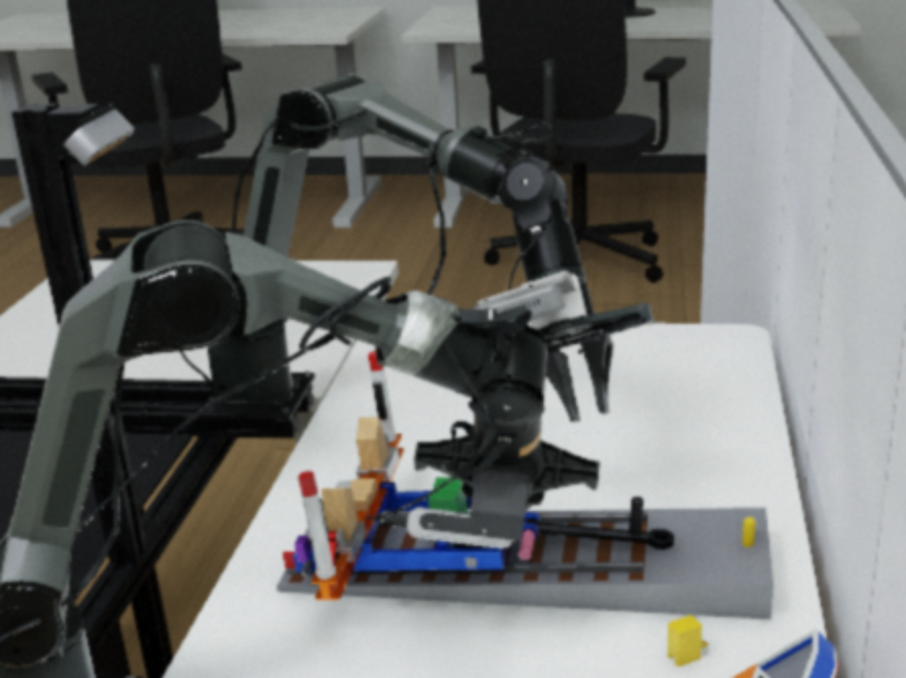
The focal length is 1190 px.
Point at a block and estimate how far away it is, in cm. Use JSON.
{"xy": [351, 528], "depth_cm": 114.2}
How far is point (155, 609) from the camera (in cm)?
162.0
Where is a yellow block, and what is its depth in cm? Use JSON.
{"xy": [687, 648], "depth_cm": 106.4}
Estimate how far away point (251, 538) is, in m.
1.287
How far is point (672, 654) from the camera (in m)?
1.072
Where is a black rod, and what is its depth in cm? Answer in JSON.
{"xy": [638, 536], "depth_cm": 118.2}
